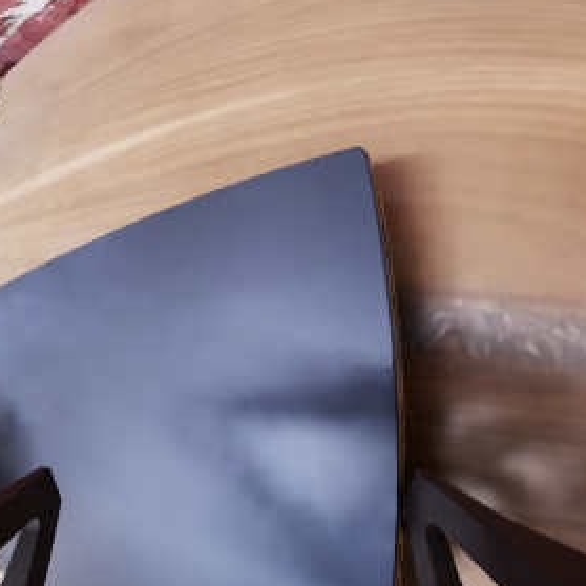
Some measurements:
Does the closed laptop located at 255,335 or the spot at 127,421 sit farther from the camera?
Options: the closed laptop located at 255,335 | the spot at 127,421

the spot at 127,421

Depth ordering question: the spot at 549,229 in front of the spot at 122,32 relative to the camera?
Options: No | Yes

Yes

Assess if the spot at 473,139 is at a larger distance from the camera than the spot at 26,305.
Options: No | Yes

No

